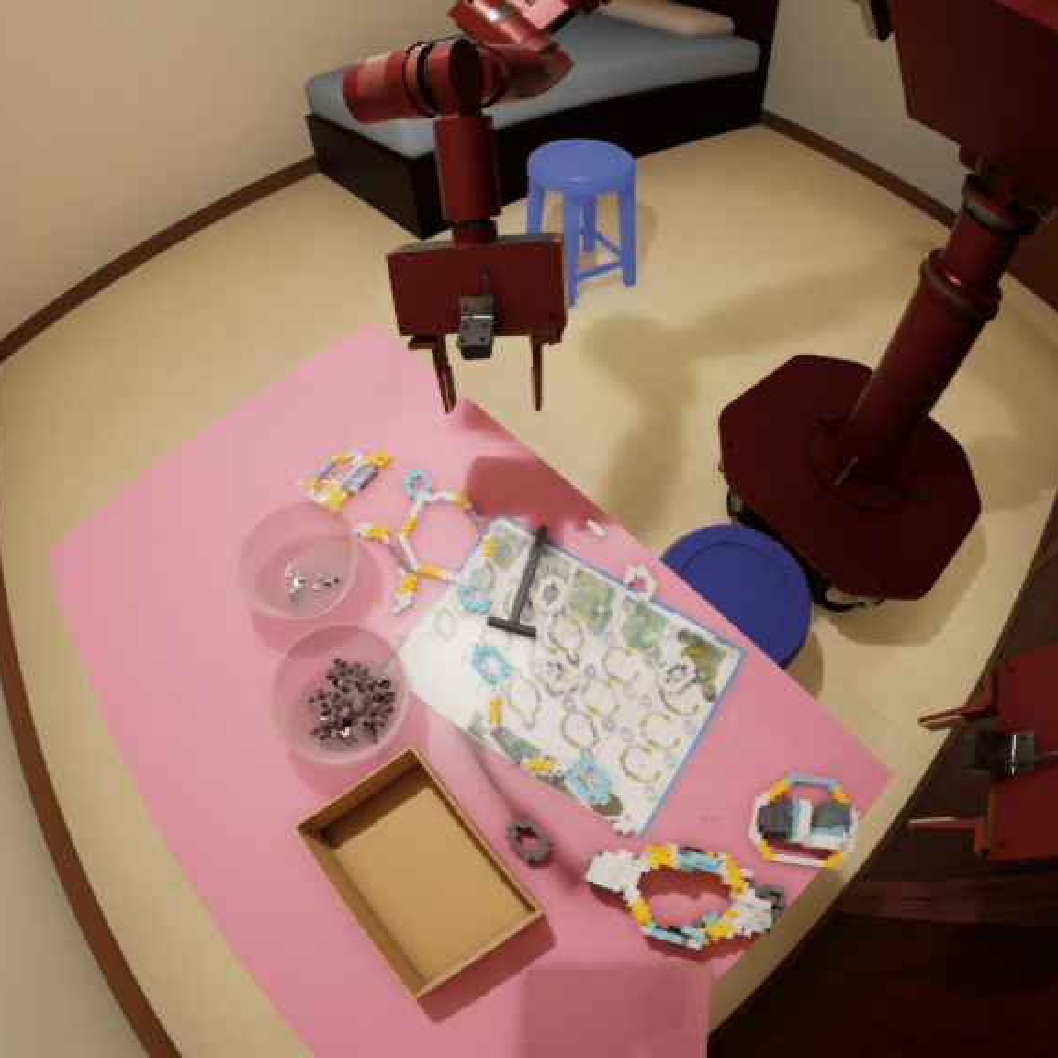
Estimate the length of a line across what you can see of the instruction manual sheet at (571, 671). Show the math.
True size: about 29.7 cm
Edges: (441, 595), (696, 746)
Size in pixels = sqrt((696 - 441)^2 + (746 - 595)^2) = 296 px
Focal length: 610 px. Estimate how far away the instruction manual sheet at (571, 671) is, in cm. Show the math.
Distance = focal length * true size / size in pixels = 610 * 29.7 / 296 = 61.2 cm
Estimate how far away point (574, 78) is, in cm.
177.0
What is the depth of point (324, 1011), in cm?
41.3
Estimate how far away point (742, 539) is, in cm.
98.5
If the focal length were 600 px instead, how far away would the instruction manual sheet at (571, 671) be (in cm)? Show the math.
Distance = focal length * true size / size in pixels = 600 * 29.7 / 296 = 60.2 cm
